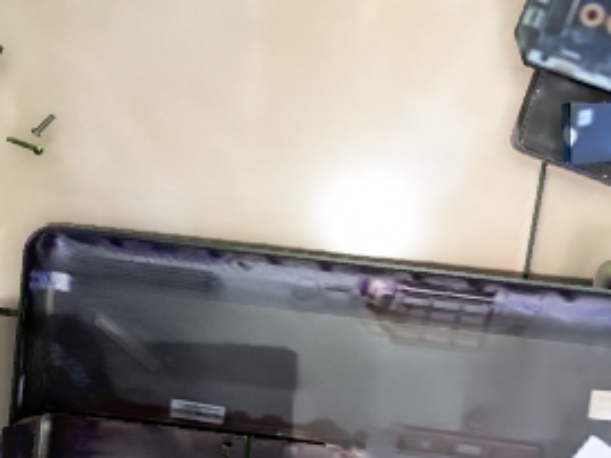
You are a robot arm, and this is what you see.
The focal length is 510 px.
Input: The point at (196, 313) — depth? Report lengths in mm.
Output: It's about 214 mm away.
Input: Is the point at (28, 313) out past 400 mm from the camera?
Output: nope
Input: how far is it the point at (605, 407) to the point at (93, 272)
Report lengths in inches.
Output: About 8.7 in, straight-line.
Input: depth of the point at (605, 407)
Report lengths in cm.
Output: About 22.8 cm.
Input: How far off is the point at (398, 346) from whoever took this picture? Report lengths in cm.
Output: The depth is 22.1 cm.
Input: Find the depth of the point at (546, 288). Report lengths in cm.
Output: It's 21.3 cm away.
